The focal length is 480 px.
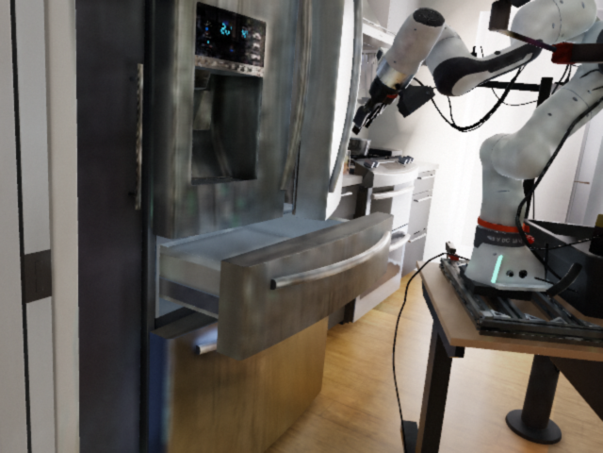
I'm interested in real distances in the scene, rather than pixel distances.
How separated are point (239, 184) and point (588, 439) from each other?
5.915 feet

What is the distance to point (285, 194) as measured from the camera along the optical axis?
5.110 feet

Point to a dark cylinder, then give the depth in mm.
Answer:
(538, 423), 1973 mm

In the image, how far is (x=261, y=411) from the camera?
1634 millimetres

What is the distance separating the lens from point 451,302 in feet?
4.238

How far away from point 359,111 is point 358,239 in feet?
1.405

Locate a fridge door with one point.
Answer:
(235, 109)

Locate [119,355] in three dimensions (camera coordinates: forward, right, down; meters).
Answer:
(1.215, -0.458, 0.323)

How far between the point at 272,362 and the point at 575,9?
51.62 inches

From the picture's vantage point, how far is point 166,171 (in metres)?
1.141

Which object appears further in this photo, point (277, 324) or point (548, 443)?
point (548, 443)

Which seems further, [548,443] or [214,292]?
[548,443]

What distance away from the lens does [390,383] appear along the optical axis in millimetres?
2283

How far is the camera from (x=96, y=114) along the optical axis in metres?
1.034

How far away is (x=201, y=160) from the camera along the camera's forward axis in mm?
1339

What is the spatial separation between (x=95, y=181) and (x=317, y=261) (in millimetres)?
580

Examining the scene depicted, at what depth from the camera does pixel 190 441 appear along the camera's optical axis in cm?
136.1

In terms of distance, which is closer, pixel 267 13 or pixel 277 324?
pixel 277 324

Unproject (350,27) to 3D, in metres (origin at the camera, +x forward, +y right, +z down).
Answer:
(1.522, 0.153, -0.624)
